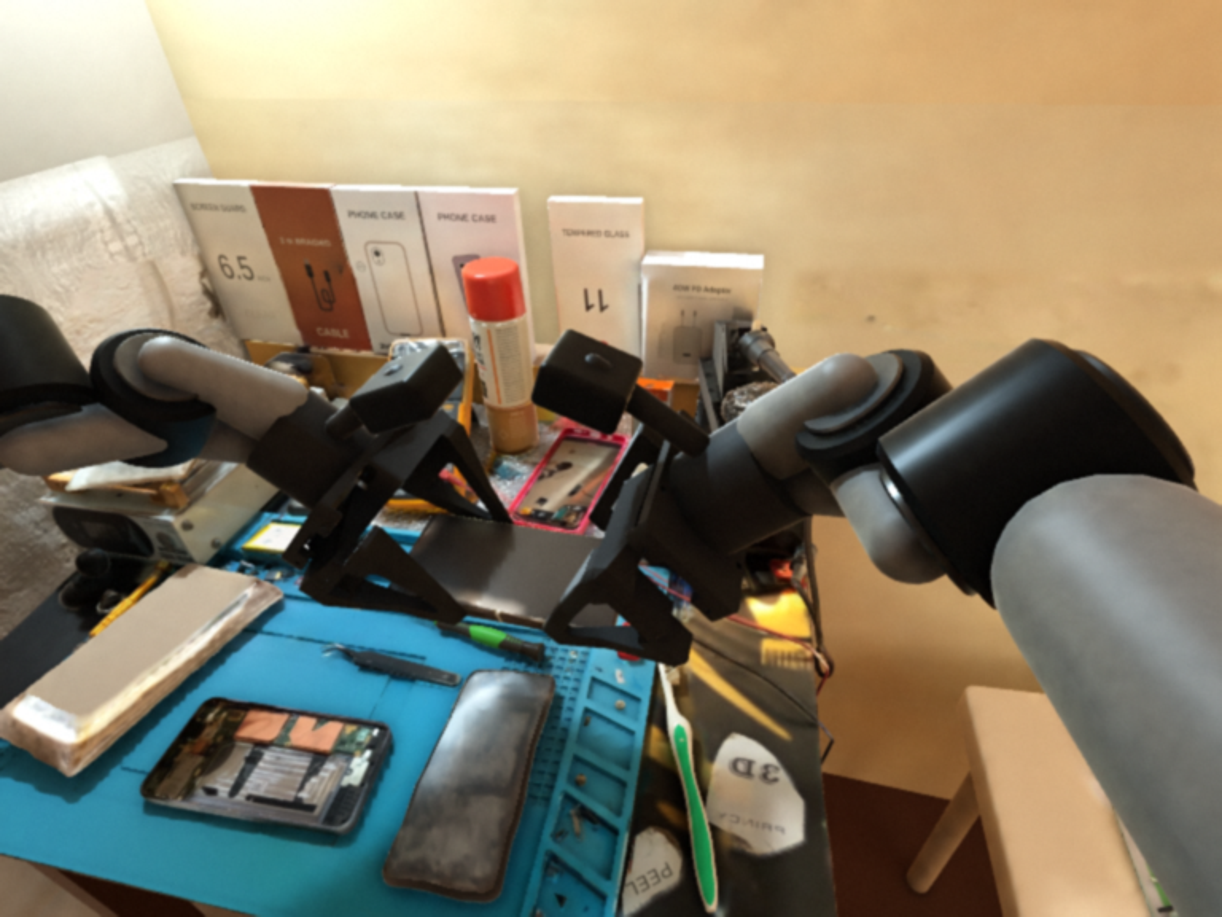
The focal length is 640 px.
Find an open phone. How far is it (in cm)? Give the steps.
Position in the image: (258, 771)
Opposite edges: (256, 821), (276, 705)
Apparent span = √((276 − 256)² + (821 − 705)²) = 118 px
Physical span ≈ 8.0 cm
Depth = focal length × physical span / apparent span = 640 × 8.0 / 118 = 43.4 cm
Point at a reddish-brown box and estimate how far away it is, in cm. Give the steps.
Position in the image: (298, 228)
Opposite edges: (292, 183), (329, 348)
Apparent span = √((329 − 292)² + (348 − 183)²) = 169 px
Physical span ≈ 18.6 cm
Depth = focal length × physical span / apparent span = 640 × 18.6 / 169 = 70.4 cm
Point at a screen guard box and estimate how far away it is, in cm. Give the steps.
Position in the image: (258, 282)
Opposite edges: (213, 180), (260, 340)
Apparent span = √((260 − 213)² + (340 − 180)²) = 167 px
Physical span ≈ 18.6 cm
Depth = focal length × physical span / apparent span = 640 × 18.6 / 167 = 71.3 cm
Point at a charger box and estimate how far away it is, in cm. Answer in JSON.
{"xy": [680, 300], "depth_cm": 62.8}
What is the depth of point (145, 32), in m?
0.649
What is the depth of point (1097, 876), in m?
0.631
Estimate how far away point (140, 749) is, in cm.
44.9
